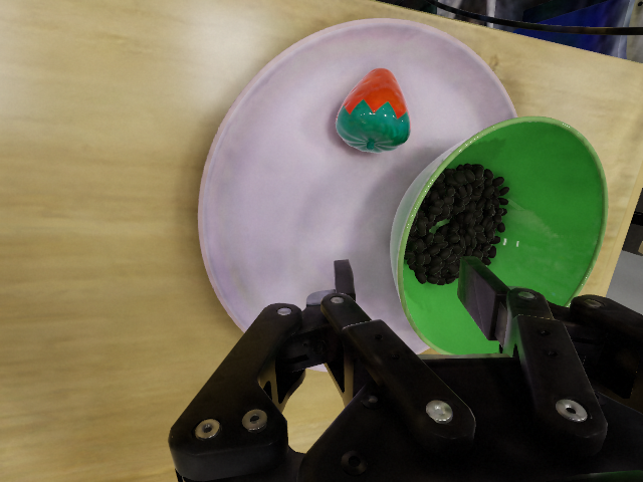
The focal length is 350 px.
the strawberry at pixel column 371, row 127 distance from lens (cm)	19.8
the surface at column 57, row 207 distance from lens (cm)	20.1
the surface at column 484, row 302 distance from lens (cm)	13.9
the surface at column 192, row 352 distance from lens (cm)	25.2
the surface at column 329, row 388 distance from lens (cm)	30.0
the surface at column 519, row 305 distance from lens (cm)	11.4
